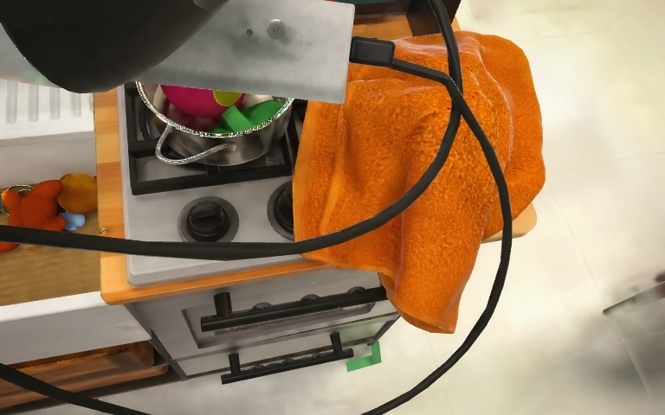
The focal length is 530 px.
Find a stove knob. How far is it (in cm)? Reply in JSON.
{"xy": [213, 217], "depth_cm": 42.5}
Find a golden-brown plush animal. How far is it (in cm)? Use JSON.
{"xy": [76, 196], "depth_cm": 51.8}
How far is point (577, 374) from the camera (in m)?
1.033
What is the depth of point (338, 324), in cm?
76.6
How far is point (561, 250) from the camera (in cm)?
115.1
